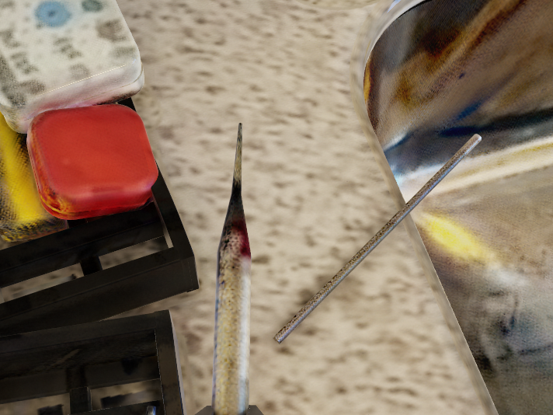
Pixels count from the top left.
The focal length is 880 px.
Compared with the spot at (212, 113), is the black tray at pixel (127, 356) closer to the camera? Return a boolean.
true
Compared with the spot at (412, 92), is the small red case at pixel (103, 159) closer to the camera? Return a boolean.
true
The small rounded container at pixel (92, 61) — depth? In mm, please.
369
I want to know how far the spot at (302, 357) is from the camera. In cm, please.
35.0
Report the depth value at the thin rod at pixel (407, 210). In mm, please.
380
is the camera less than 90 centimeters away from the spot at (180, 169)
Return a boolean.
true
